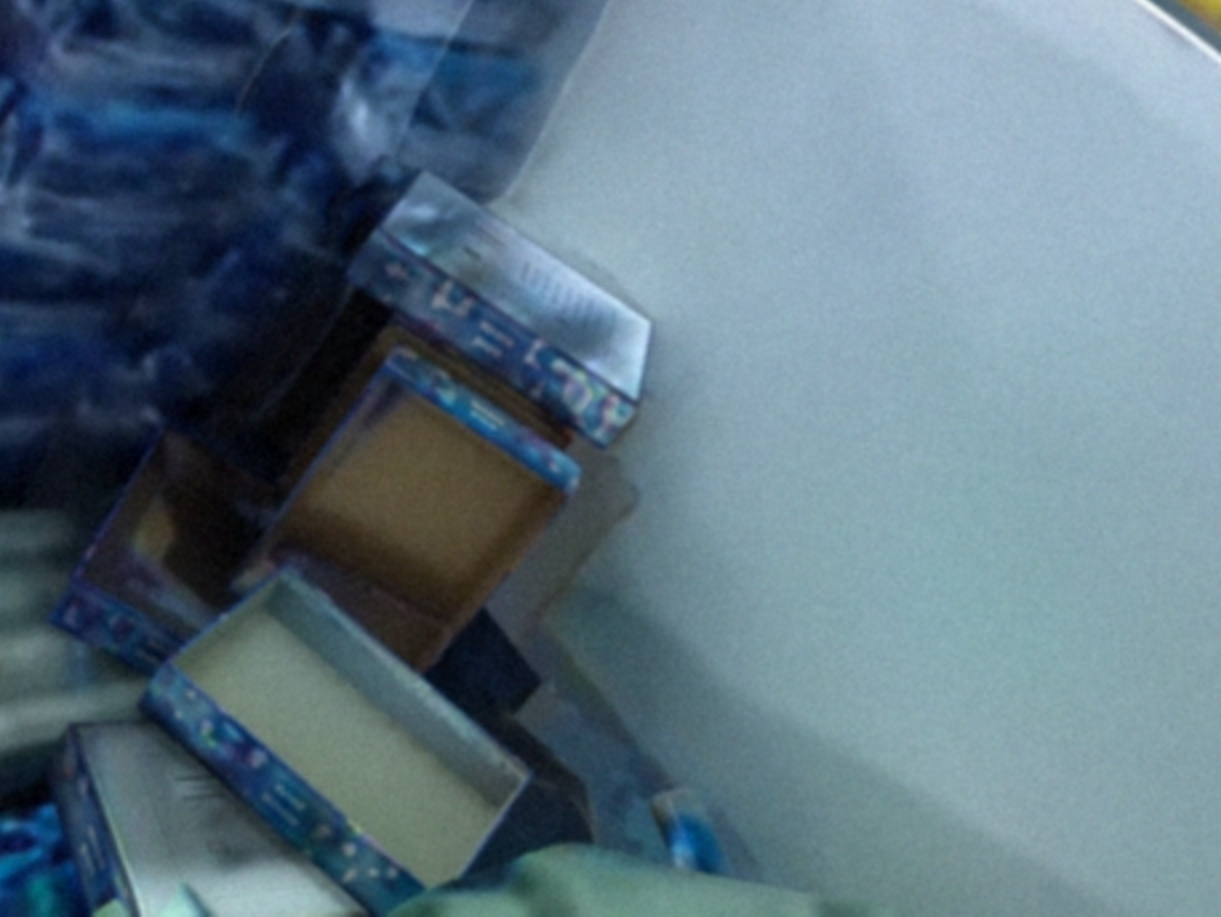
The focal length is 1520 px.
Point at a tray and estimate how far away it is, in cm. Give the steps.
Pixel: (603, 358)
Edges: (381, 220), (642, 393)
Size in the image = √((642 − 381)² + (393 − 220)²) = 313 px
Physical size ≈ 16.3 cm
Depth = focal length × physical size / size in the image = 1520 × 16.3 / 313 = 79.2 cm
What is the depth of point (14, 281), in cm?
76.5
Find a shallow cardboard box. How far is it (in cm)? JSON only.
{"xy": [134, 822], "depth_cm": 65.2}
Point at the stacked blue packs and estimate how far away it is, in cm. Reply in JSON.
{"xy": [254, 233], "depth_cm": 85.2}
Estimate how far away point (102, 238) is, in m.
0.783
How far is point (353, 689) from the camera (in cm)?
78.5
